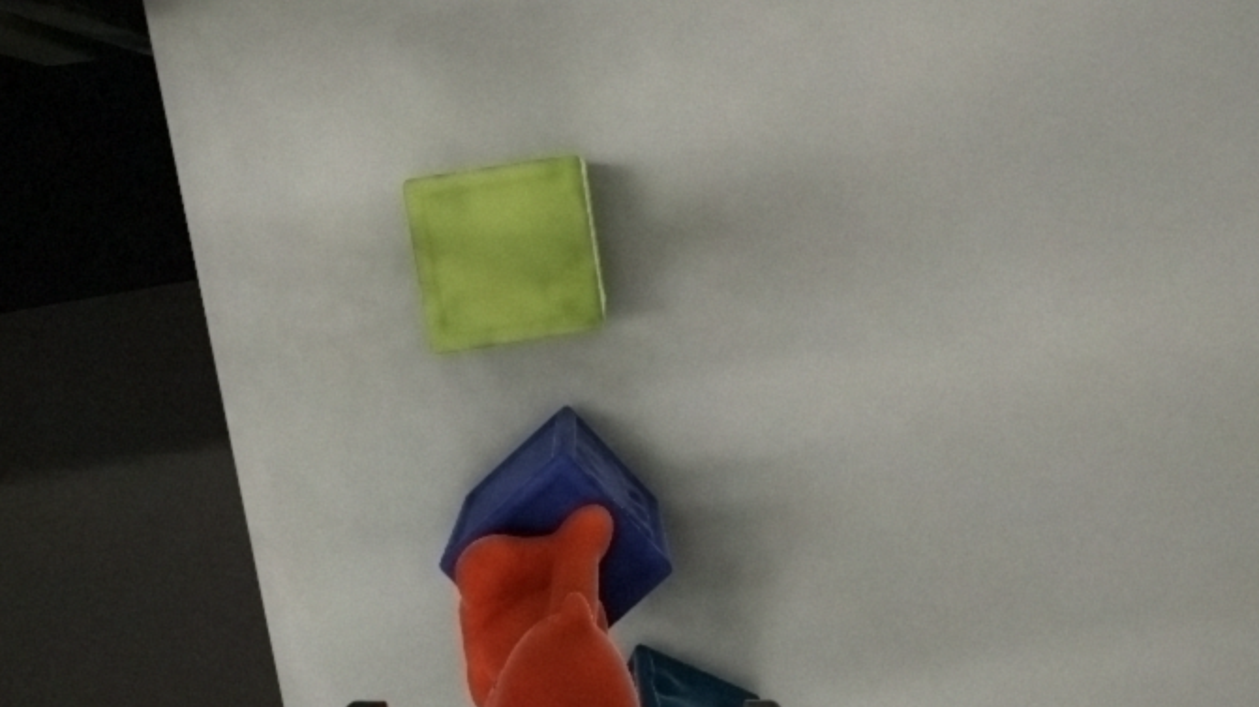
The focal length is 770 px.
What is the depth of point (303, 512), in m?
0.30
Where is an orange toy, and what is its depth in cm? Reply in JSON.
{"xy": [582, 696], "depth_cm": 17.1}
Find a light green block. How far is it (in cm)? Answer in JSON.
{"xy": [524, 220], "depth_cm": 23.2}
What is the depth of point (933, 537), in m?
0.30
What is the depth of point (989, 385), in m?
0.29
